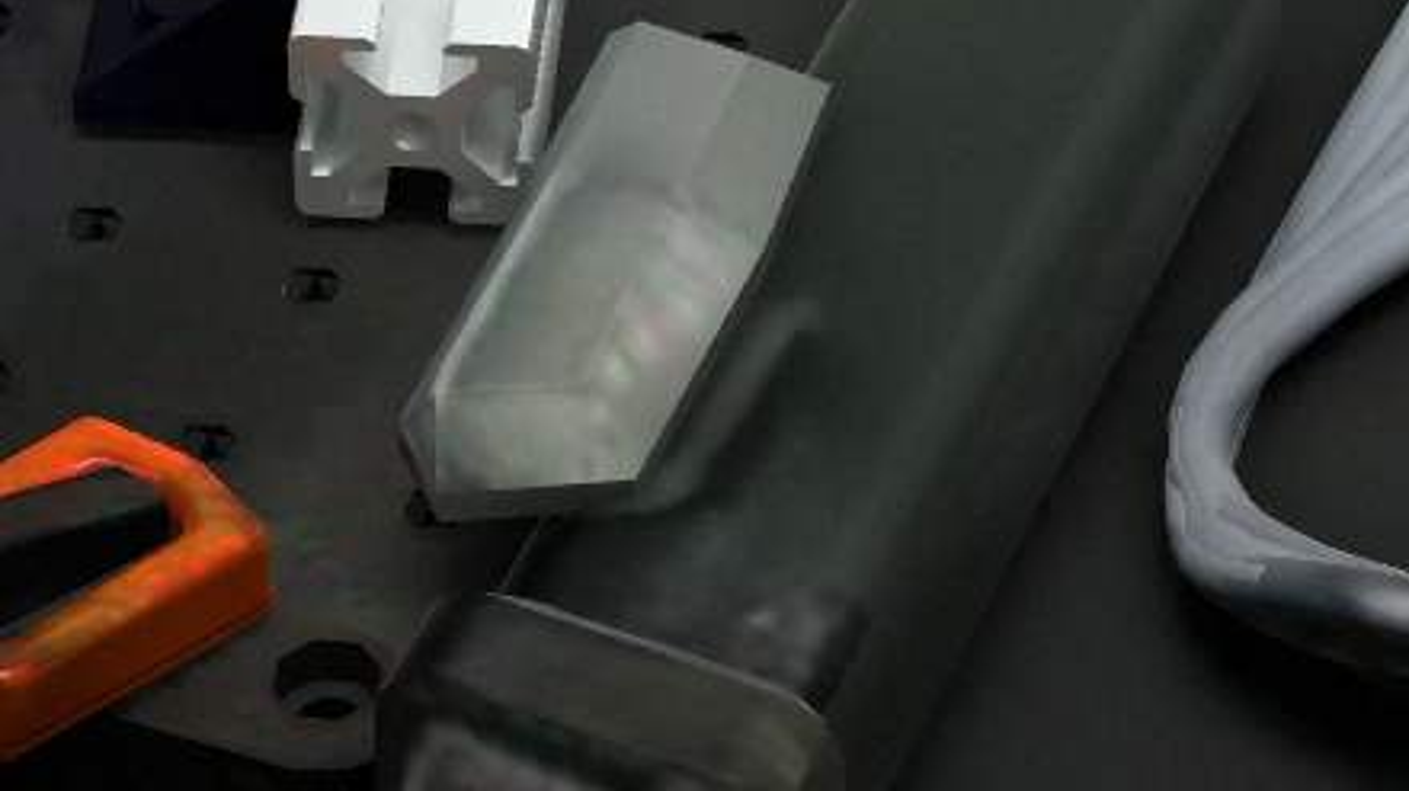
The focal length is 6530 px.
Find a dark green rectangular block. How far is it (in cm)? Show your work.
Location: (1051, 17)
Edge pixels: (532, 179), (1062, 458)
Apparent size = √((1062 - 532)² + (458 - 179)²) = 599 px
Actual size ≈ 6.3 cm
Distance from the camera = focal length · actual size / apparent size = 6530 · 6.3 / 599 = 68.7 cm
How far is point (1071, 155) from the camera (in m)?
0.675
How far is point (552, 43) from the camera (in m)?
0.701
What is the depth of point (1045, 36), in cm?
68.8
